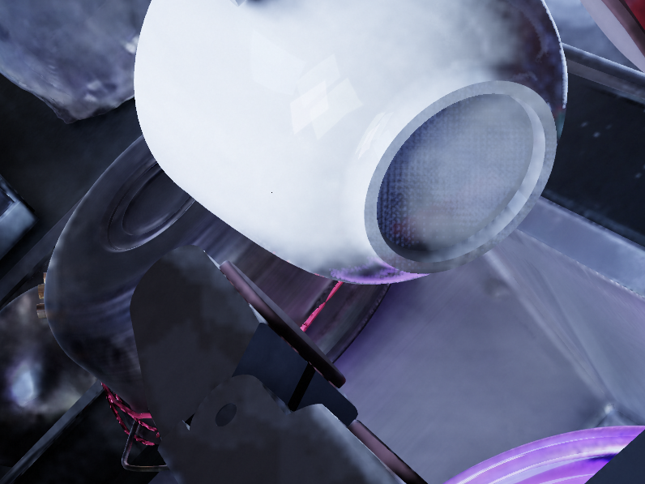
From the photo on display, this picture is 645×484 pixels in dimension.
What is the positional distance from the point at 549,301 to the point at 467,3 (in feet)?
1.891

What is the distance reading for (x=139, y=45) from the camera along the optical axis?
32.9 centimetres

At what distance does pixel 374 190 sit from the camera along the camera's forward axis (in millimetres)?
302

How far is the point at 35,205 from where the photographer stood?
1.192 m

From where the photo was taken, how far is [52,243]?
112.7cm

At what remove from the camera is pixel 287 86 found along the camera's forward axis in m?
0.300

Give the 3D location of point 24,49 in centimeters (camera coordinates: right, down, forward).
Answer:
(-23.2, -15.0, 115.3)

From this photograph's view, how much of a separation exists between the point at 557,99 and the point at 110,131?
0.905 m

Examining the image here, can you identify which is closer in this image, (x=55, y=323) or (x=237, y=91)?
(x=237, y=91)

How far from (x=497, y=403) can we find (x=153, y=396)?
0.633 metres

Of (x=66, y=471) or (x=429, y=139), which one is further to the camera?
(x=66, y=471)

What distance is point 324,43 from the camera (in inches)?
11.69

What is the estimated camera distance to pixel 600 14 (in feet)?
0.991

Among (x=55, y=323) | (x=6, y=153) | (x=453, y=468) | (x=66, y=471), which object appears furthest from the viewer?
(x=6, y=153)

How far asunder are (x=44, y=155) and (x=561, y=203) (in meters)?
0.589

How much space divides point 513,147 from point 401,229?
3.0cm

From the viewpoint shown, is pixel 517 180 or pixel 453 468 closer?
pixel 517 180

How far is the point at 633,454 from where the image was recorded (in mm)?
173

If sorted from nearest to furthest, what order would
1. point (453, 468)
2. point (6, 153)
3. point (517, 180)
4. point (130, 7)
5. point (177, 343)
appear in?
point (177, 343) → point (517, 180) → point (453, 468) → point (130, 7) → point (6, 153)

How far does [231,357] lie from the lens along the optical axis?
0.922 ft

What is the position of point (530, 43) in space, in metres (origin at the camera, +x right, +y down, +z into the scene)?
(0.044, -0.042, 0.311)

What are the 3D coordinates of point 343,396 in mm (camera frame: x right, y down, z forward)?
(4, 31, 298)

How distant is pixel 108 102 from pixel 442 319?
449 mm
